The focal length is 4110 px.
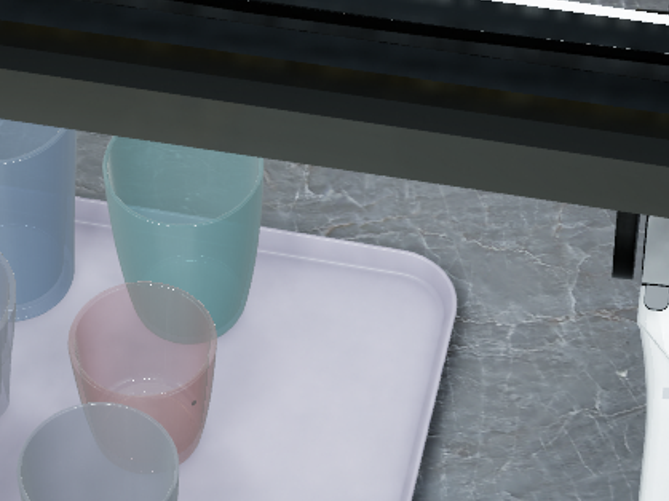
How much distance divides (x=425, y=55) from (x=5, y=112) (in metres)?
0.110

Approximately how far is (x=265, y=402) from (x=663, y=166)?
1105 millimetres

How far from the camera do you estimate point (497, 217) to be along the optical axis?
7.173ft

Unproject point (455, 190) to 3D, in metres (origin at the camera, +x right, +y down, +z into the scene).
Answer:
(0.065, -0.032, 2.198)

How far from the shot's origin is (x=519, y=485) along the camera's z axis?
2.079m

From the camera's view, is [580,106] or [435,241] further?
[435,241]

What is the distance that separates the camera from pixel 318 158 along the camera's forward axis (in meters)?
1.035

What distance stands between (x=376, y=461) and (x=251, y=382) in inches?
3.20

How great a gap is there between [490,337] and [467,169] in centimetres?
111.3

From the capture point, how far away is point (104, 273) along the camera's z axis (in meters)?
2.158

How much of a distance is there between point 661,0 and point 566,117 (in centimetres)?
127.5

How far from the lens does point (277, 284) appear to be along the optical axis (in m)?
2.153

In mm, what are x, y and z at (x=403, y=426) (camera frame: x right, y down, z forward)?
(35, 90, 2096)

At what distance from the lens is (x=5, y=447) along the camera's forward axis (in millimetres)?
2089

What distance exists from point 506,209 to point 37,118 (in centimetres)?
115.7

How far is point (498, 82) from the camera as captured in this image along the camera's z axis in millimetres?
1015

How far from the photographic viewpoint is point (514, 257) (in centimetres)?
217.0

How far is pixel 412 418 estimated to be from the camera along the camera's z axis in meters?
2.100

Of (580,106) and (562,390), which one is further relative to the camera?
(562,390)

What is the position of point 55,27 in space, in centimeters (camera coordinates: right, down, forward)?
(-7.0, -5.6, 102.7)
